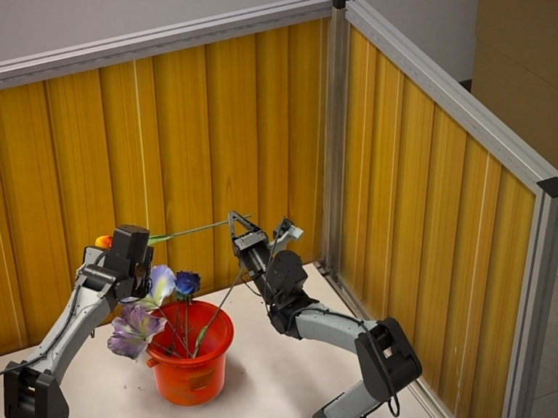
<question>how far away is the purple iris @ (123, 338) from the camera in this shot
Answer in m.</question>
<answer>2.47 meters</answer>
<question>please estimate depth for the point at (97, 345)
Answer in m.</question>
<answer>2.73 meters</answer>
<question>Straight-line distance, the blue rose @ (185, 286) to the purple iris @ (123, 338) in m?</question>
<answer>0.19 meters</answer>
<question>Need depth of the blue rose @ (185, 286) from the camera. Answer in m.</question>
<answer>2.58 meters</answer>
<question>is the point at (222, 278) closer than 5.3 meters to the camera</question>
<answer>yes</answer>
